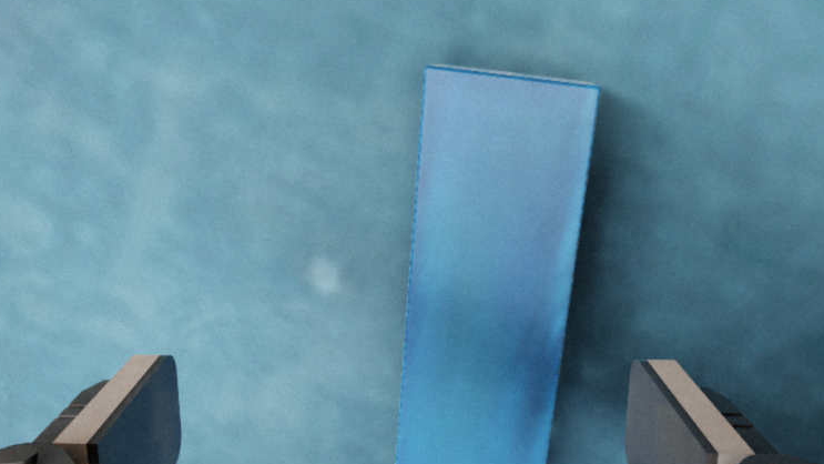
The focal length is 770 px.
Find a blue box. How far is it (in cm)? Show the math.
Position in the image: (468, 203)
Endpoints: (408, 291), (567, 314)
Span in pixels = sqrt((567 - 408)^2 + (314 - 291)^2) = 161 px
True span: about 5.2 cm
Depth = focal length * true span / span in pixels = 770 * 5.2 / 161 = 24.9 cm
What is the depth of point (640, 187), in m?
0.27
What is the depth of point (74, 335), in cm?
33.4
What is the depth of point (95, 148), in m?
0.31
